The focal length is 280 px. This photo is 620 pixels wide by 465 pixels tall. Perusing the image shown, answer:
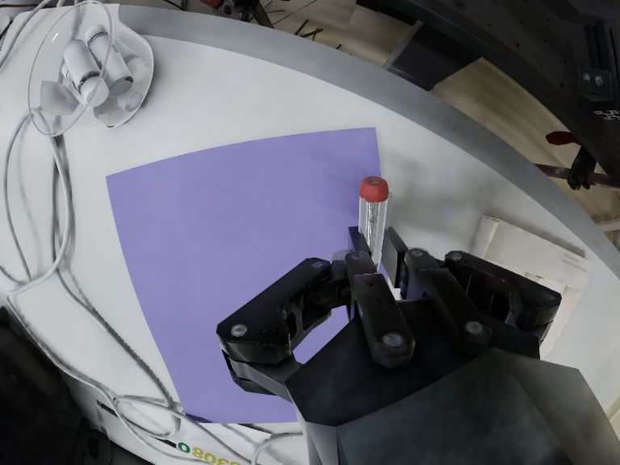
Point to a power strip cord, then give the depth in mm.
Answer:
(231, 451), 269 mm

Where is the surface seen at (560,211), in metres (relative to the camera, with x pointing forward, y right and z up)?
(0.215, 0.274, 0.022)

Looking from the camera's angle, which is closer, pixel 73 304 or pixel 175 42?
pixel 175 42

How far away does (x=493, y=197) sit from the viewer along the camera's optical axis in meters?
0.215

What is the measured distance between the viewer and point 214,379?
0.912 ft

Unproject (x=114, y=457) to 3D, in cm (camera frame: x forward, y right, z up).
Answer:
(33.7, -41.0, -47.0)

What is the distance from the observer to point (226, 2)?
2.488ft

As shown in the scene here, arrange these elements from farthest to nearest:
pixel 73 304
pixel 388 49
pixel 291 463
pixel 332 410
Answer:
1. pixel 388 49
2. pixel 291 463
3. pixel 73 304
4. pixel 332 410

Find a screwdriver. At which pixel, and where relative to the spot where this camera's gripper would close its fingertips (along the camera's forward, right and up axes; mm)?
(381, 208), offset (-29, 0, 17)

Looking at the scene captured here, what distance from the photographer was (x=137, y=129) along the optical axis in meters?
0.211

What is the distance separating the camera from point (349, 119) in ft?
0.673

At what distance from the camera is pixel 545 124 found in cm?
81.4

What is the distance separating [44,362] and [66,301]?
21.3cm

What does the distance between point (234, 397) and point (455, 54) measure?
51.8 cm

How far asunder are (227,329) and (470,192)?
225 mm

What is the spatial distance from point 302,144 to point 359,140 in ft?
0.148

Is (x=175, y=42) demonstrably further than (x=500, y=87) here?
No

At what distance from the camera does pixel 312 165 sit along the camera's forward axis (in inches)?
8.43

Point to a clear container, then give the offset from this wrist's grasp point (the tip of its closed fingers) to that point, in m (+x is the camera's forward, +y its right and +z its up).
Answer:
[56,115], offset (-0.006, -0.268, 0.112)

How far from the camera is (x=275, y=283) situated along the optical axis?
0.342 ft
